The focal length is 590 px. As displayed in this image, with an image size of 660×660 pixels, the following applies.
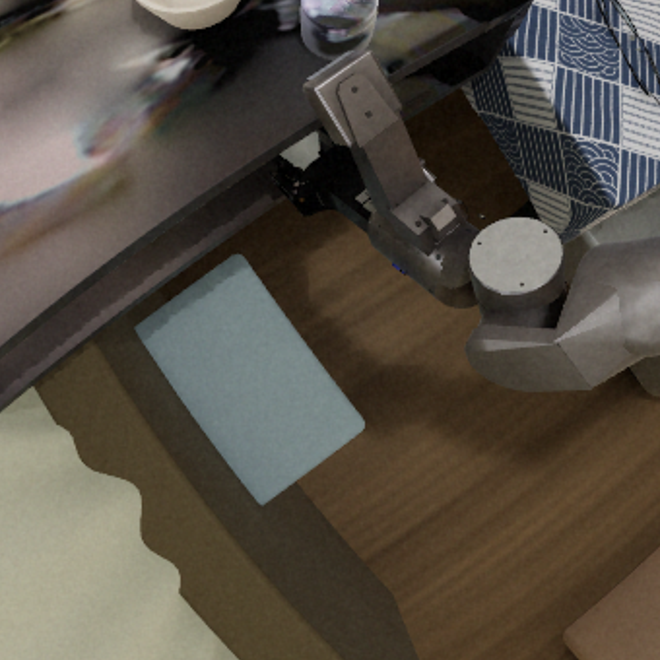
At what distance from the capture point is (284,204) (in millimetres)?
1266

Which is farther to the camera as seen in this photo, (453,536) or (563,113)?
(453,536)

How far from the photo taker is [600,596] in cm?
120.0

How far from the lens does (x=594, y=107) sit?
51.0cm

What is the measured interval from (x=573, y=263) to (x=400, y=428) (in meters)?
0.501

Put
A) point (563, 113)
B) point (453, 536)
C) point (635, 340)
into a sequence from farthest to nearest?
point (453, 536), point (563, 113), point (635, 340)

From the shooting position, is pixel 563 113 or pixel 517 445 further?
pixel 517 445

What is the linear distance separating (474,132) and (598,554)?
1.048 metres

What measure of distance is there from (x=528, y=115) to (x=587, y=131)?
0.077 metres

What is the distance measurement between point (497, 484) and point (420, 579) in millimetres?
273

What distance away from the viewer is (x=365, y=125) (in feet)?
1.105

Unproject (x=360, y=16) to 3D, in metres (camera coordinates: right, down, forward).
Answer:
(0.016, -0.231, 0.391)

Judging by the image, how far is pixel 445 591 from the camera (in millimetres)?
1199

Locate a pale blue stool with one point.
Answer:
(278,383)

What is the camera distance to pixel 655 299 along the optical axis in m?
0.270

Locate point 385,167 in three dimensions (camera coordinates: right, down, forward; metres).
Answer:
(0.034, -0.102, 0.360)

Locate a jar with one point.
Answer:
(346, 28)

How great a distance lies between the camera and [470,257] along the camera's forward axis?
34.7cm

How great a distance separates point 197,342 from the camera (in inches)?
31.00
